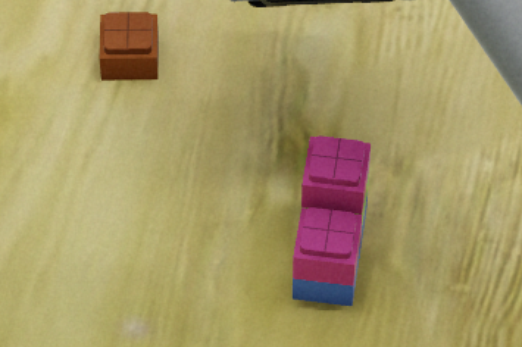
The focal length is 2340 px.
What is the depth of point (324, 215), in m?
1.203
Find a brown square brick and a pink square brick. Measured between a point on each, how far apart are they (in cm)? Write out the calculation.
Brown square brick: at (138, 31), depth ≈ 129.4 cm
Pink square brick: at (322, 183), depth ≈ 119.6 cm
Gap in the image plane ≈ 13.4 cm
Depth gap = 129.4 - 119.6 = 9.8 cm
Distance = √(gap in the image plane² + depth gap²) = √(13.4² + 9.8²) = 16.6 cm
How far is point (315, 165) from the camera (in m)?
1.196
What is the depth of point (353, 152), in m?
1.201
